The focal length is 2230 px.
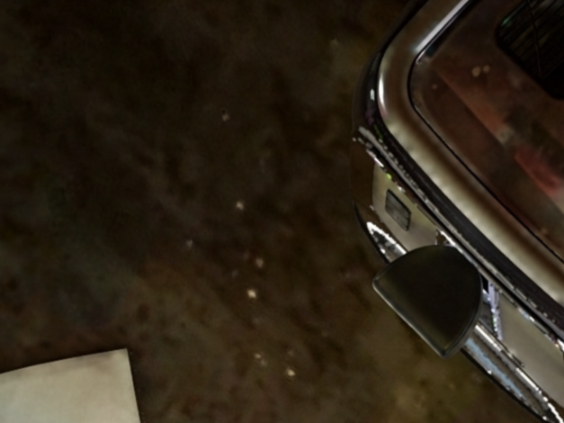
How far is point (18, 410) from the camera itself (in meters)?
0.925

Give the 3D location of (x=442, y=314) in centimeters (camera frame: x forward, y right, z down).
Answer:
(76.9, 5.5, 3.5)

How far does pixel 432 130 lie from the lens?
2.437ft

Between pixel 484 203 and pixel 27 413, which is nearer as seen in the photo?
pixel 484 203

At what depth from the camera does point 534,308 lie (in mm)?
729

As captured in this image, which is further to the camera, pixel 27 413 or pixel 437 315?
pixel 27 413

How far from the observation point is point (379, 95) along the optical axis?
74.3cm

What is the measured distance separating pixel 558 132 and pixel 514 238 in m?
0.038

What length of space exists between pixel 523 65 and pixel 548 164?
0.114 feet

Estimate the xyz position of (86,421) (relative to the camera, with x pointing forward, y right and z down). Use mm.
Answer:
(919, -80, 86)

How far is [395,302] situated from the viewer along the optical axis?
2.539 ft

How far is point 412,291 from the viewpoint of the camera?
772 mm

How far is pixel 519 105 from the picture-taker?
0.736 m

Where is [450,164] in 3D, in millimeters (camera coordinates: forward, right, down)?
(733, 55, -16)

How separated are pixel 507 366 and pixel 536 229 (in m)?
0.144

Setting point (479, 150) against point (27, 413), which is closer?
point (479, 150)

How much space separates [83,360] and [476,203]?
252mm

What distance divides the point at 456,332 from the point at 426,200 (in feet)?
0.175

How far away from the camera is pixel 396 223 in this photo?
2.766 feet

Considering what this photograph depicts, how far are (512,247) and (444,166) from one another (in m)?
0.035

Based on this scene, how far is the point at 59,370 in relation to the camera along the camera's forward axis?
0.925m
